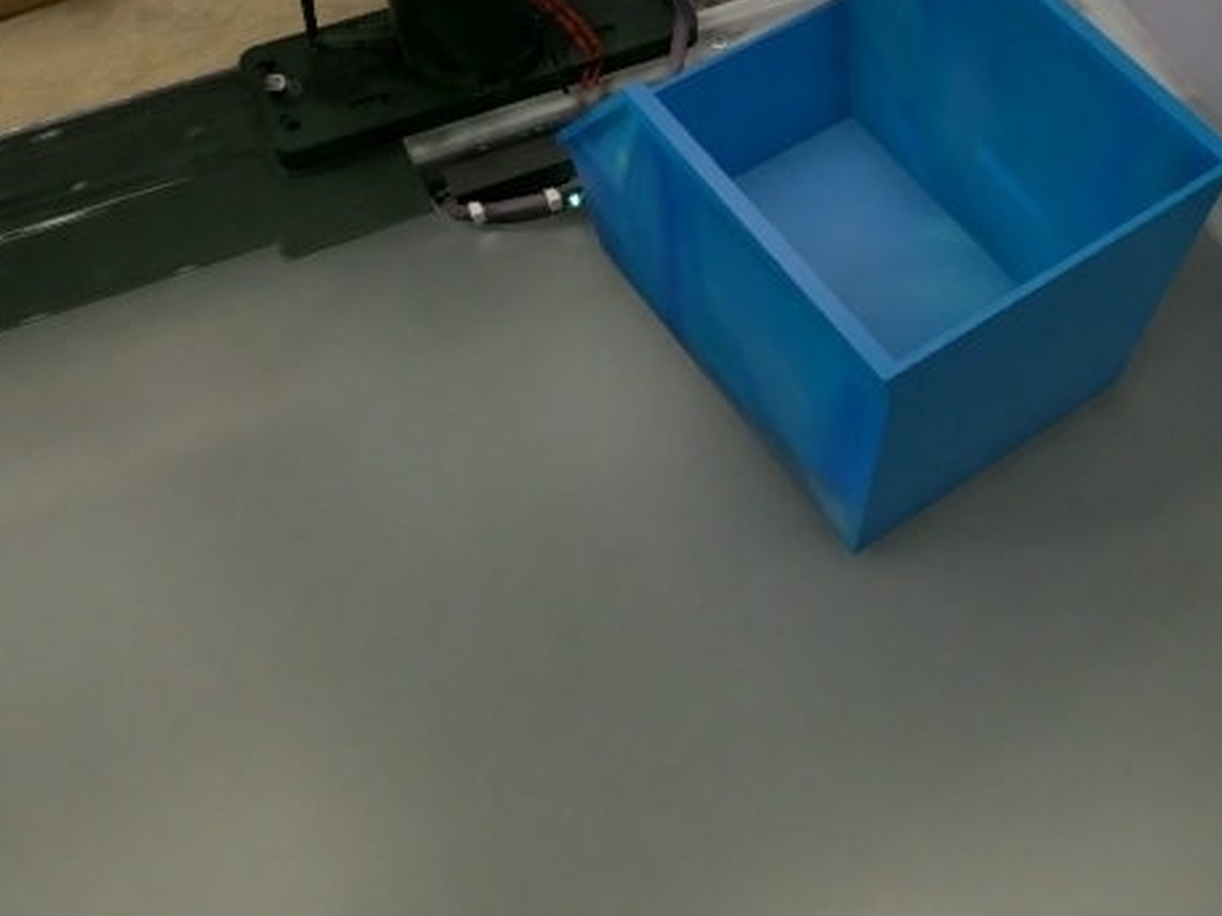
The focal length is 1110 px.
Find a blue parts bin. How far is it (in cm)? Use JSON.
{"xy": [997, 214], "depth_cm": 45.3}
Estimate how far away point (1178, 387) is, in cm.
45.3
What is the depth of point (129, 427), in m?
0.432
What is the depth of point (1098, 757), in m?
0.390
